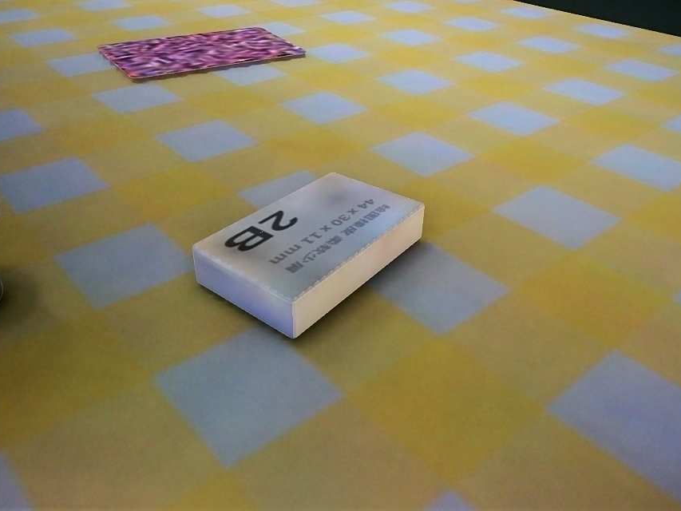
the point at column 174, row 474 distance from lens - 0.10 m
the pink patterned card @ column 192, row 49 z-depth - 0.30 m
distance the pink patterned card @ column 192, row 49 to the point at column 216, row 404 - 0.23 m
the point at column 441, row 177 depth from viewpoint - 0.20 m
the small white eraser @ column 275, row 281 camera distance - 0.13 m
the small white eraser @ column 275, row 281 ↔ the point at column 6, row 51 distance - 0.25 m
